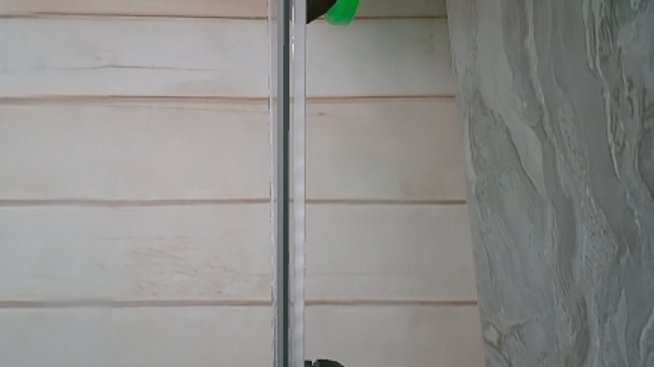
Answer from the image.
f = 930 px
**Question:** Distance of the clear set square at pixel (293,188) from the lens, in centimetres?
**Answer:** approximately 8.2 cm

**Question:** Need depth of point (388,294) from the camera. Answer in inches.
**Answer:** approximately 24.3 in

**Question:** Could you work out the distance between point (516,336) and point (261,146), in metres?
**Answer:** approximately 0.217 m

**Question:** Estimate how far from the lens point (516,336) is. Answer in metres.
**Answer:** approximately 0.531 m

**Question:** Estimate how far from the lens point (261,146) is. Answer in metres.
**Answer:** approximately 0.643 m

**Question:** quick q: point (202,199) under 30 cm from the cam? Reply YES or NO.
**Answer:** NO

